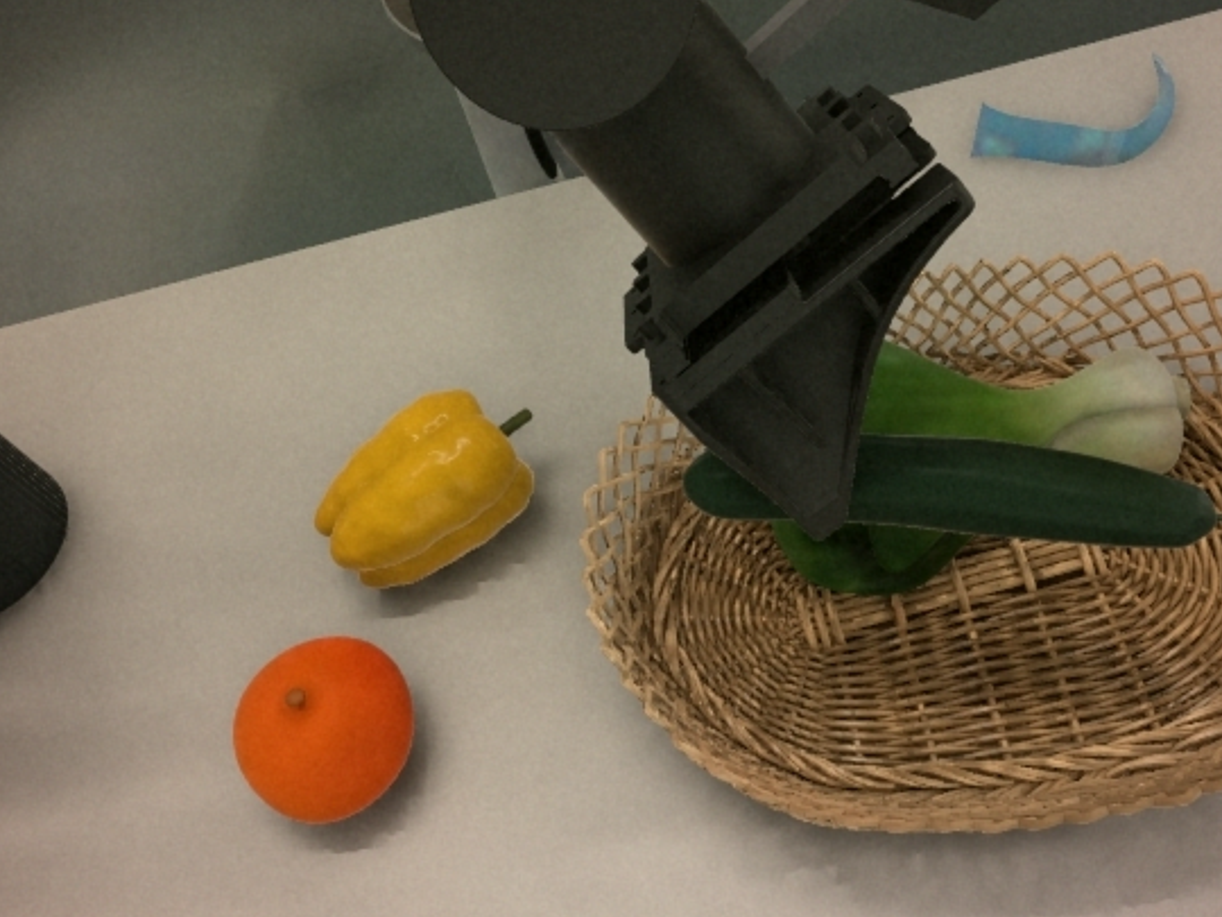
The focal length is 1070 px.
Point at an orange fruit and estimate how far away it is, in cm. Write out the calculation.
Pixel: (320, 750)
Edge pixels: (264, 666), (386, 789)
Size in pixels = sqrt((386 - 264)**2 + (789 - 666)**2) = 173 px
Real size ~ 7.2 cm
Depth = focal length * real size / size in pixels = 1070 * 7.2 / 173 = 44.5 cm
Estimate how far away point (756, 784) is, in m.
0.384
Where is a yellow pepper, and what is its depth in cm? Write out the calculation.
Pixel: (424, 510)
Edge pixels: (337, 564), (525, 407)
Size in pixels = sqrt((525 - 337)**2 + (564 - 407)**2) = 245 px
Real size ~ 11.2 cm
Depth = focal length * real size / size in pixels = 1070 * 11.2 / 245 = 48.9 cm
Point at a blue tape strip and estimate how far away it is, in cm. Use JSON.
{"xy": [1073, 139], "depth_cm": 56.7}
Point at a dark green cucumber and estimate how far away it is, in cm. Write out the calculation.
Pixel: (1137, 517)
Edge pixels: (1080, 543), (1089, 455)
Size in pixels = sqrt((1089 - 1080)**2 + (543 - 455)**2) = 88 px
Real size ~ 2.9 cm
Depth = focal length * real size / size in pixels = 1070 * 2.9 / 88 = 35.3 cm
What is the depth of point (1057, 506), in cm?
33.9
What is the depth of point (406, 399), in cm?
56.9
